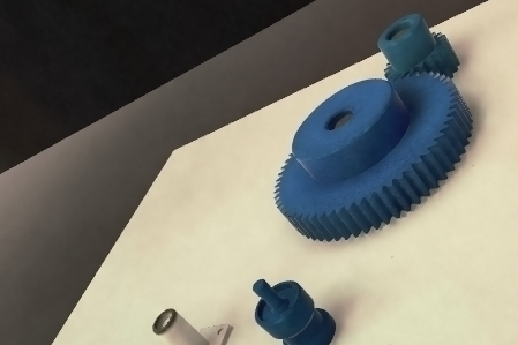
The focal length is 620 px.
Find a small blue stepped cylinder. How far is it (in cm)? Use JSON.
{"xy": [305, 322], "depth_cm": 14.1}
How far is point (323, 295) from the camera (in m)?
0.160
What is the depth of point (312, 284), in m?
0.167
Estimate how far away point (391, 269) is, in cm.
15.1
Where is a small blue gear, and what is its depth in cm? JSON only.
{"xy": [433, 57], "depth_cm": 19.2}
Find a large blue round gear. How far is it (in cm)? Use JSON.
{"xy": [405, 127], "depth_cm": 17.1}
